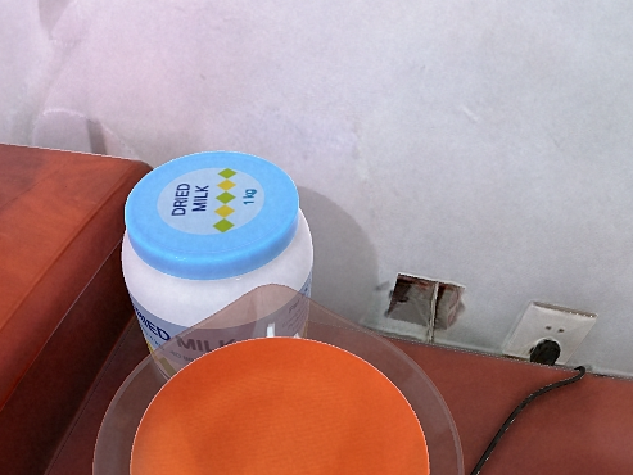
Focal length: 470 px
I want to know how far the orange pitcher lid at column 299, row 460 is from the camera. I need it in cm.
The orange pitcher lid at column 299, row 460 appears at a camera distance of 12.1 centimeters.
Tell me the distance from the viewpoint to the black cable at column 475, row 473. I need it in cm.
As far as I can tell, the black cable at column 475, row 473 is 32.2 centimeters from the camera.
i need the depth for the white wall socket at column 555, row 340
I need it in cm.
In camera coordinates, the white wall socket at column 555, row 340 has a depth of 46.7 centimeters.
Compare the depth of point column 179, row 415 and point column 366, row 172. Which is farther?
Of point column 179, row 415 and point column 366, row 172, the more distant from the viewpoint is point column 366, row 172.
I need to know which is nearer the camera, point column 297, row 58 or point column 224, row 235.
When point column 297, row 58 and point column 224, row 235 are compared by distance to the camera, the closer is point column 224, row 235.
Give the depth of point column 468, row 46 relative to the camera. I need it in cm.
Measured from the camera, point column 468, row 46 is 31.5 centimeters away.
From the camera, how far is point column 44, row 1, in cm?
In this image, the depth of point column 44, row 1 is roughly 35.2 centimeters.
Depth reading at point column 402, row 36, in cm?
The estimated depth of point column 402, row 36 from the camera is 32.2 centimeters.
